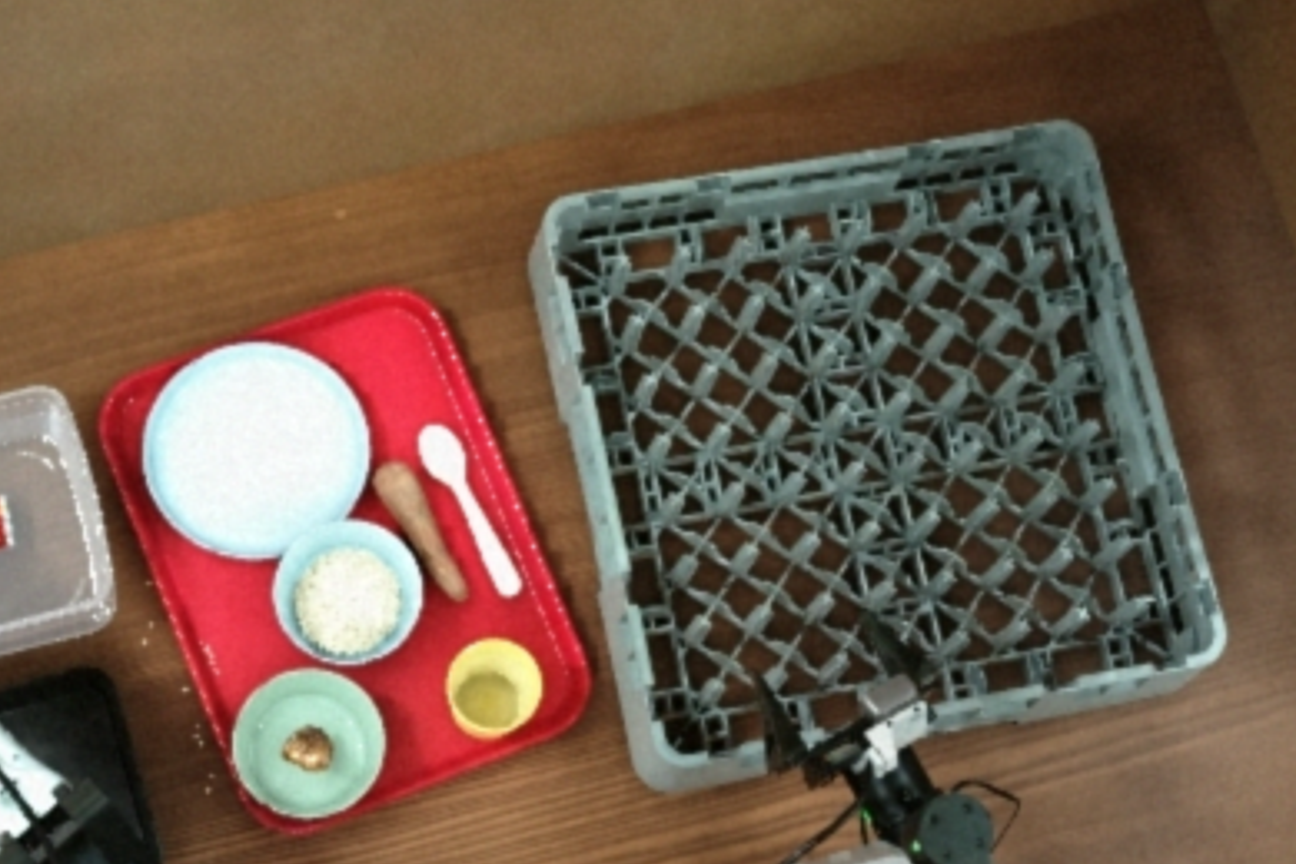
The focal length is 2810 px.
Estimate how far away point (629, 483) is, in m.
2.398
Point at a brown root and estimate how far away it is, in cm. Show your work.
Location: (403, 500)
Opposite edges: (387, 465), (453, 597)
Size in pixels = sqrt((453 - 387)**2 + (597 - 465)**2) = 148 px
Real size ~ 12.3 cm
Depth = focal length * real size / size in pixels = 2810 * 12.3 / 148 = 233.5 cm
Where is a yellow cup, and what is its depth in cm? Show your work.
Location: (500, 689)
Opposite edges: (495, 638), (495, 736)
Size in pixels = 736 - 638 = 98 px
Real size ~ 8.2 cm
Depth = focal length * real size / size in pixels = 2810 * 8.2 / 98 = 235.1 cm
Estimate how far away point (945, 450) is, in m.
2.451
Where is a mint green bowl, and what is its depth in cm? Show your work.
Location: (280, 699)
Opposite edges: (241, 777), (375, 710)
Size in pixels = sqrt((375 - 241)**2 + (777 - 710)**2) = 150 px
Real size ~ 11.8 cm
Depth = focal length * real size / size in pixels = 2810 * 11.8 / 150 = 221.1 cm
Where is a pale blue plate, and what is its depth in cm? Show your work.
Location: (224, 483)
Opposite edges: (158, 504), (349, 392)
Size in pixels = sqrt((349 - 158)**2 + (504 - 392)**2) = 221 px
Real size ~ 18.3 cm
Depth = focal length * real size / size in pixels = 2810 * 18.3 / 221 = 232.7 cm
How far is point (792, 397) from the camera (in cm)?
244.5
